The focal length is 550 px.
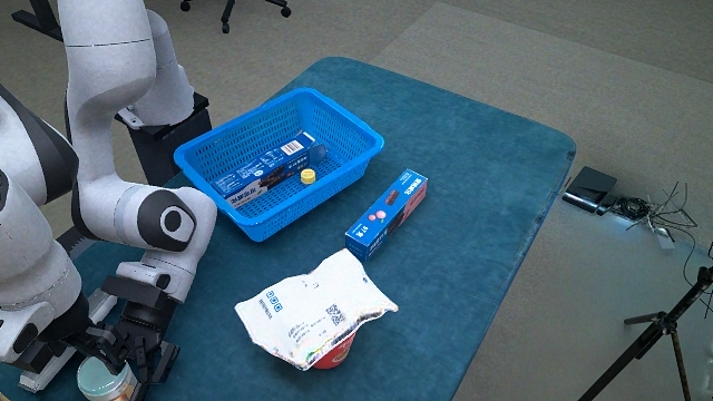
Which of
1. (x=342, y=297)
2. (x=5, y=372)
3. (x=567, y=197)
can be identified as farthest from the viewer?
(x=567, y=197)

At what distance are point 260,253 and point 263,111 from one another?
0.32m

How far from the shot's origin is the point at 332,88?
1.40 meters

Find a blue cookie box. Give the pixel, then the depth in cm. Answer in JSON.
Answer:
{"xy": [384, 222], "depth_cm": 102.5}

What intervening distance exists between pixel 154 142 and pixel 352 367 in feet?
2.44

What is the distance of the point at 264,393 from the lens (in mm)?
852

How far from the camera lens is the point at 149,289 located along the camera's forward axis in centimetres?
80.2

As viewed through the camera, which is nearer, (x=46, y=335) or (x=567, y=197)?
(x=46, y=335)

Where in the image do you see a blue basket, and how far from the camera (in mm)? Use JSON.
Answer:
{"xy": [306, 113], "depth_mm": 1240}

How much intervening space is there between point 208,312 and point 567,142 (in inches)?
34.33

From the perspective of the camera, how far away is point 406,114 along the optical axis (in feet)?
4.37

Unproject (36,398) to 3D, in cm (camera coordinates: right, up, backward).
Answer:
(-49.2, -30.4, -84.3)

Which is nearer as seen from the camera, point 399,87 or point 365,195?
point 365,195

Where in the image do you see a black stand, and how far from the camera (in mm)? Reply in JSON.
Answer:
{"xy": [662, 323], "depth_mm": 1329}

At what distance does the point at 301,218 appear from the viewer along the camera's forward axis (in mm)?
1098

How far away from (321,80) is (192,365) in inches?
31.83

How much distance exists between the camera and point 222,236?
3.493ft

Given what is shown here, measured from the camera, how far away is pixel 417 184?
3.588 feet

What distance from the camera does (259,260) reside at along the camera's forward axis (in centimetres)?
102.7

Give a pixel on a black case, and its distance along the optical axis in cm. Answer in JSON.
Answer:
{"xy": [582, 189], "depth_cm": 217.2}

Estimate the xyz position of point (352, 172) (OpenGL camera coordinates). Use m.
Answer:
(-0.008, 0.057, -1.106)
